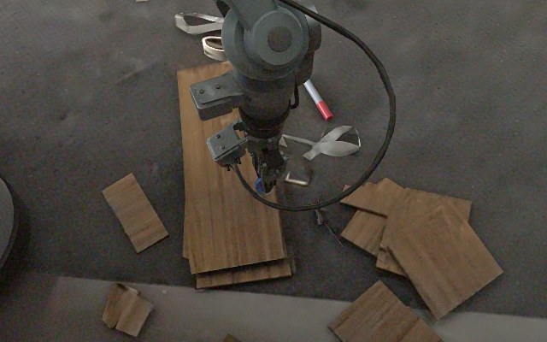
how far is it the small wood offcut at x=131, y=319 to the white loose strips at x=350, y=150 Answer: Roughly 48.0 cm.
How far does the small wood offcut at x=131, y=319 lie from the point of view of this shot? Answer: Roughly 71.5 cm.
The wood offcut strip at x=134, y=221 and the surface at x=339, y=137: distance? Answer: Roughly 41.5 cm.
